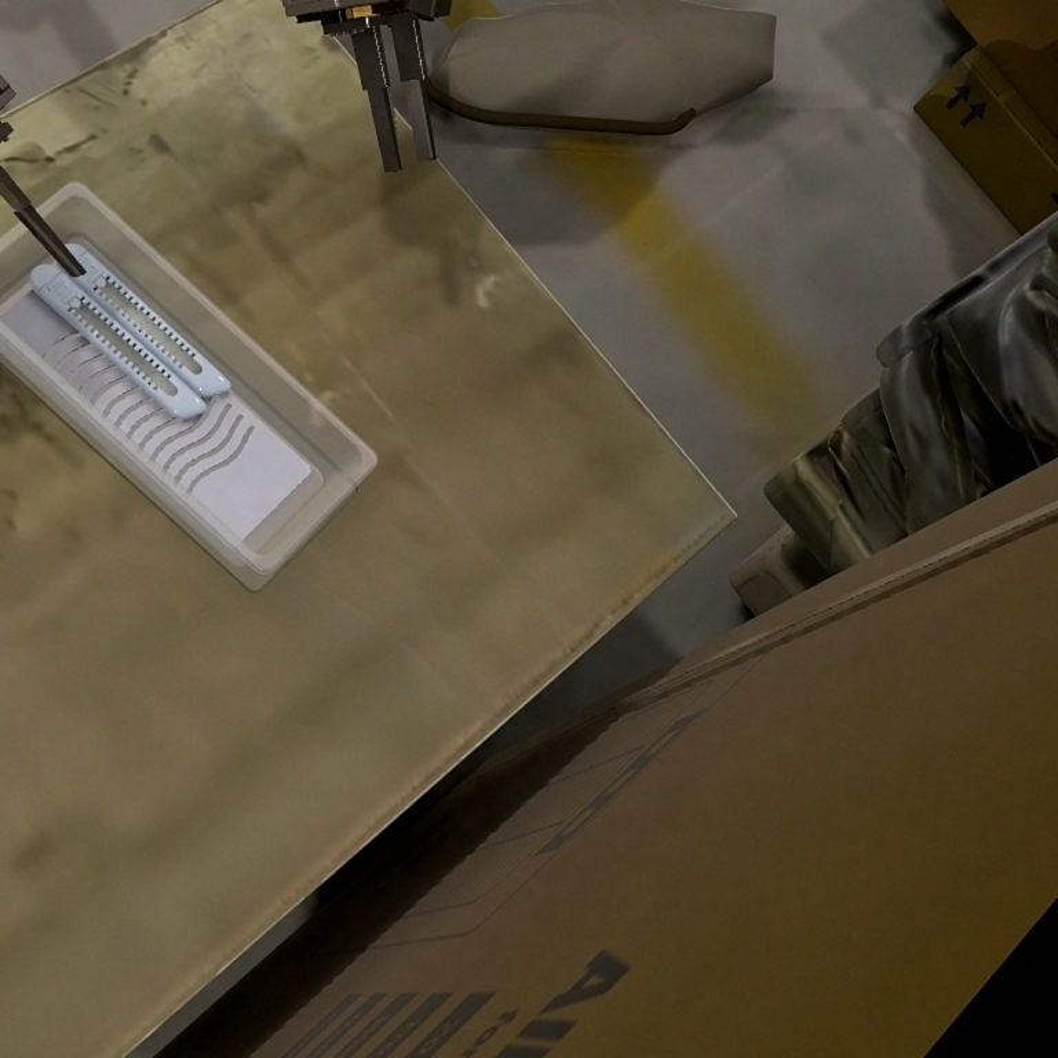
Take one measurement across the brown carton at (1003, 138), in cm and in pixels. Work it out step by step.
Actual size ≈ 14.6 cm
Edge pixels: (965, 171), (1034, 112)
Apparent size = √((1034 - 965)² + (171 - 112)²) = 91 px
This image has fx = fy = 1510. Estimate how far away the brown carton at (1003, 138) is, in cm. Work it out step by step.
Distance = focal length × actual size / apparent size = 1510 × 14.6 / 91 = 242.3 cm
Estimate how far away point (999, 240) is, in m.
2.37
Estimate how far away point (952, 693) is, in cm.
56.7
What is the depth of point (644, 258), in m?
2.16
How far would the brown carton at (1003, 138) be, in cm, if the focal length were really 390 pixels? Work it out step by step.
Distance = focal length × actual size / apparent size = 390 × 14.6 / 91 = 62.6 cm
